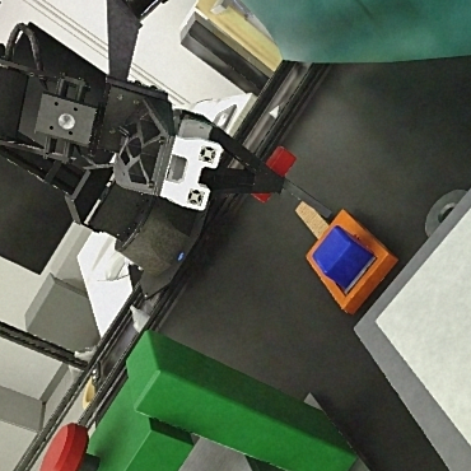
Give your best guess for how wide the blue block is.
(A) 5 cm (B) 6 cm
(A)
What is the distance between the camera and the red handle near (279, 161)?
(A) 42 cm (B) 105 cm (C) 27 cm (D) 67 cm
(A)
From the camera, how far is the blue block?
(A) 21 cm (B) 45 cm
(B)
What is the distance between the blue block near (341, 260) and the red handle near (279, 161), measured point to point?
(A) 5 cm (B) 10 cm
(B)
